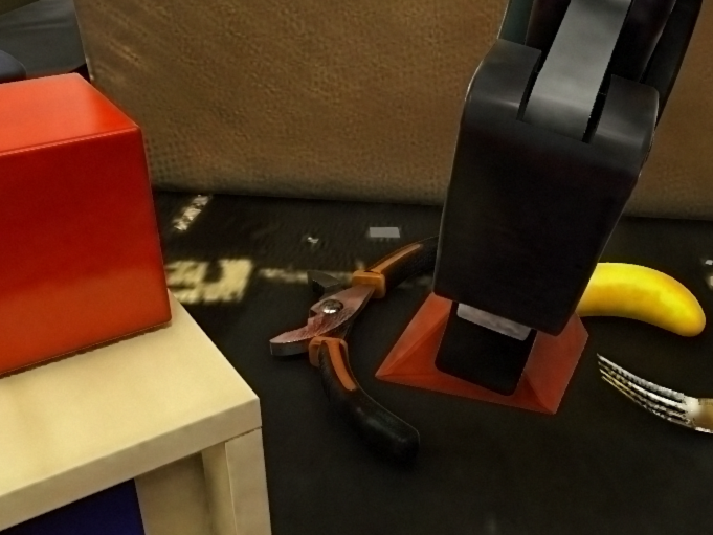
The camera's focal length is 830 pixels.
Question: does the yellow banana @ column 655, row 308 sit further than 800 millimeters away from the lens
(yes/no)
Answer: no

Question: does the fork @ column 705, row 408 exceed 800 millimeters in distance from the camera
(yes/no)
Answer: no

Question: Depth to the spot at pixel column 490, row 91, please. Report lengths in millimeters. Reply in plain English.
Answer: The camera is separated from the spot at pixel column 490, row 91 by 117 millimeters.

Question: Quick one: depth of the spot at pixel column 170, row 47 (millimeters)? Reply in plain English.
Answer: The spot at pixel column 170, row 47 lies at roughly 550 millimeters from the camera.

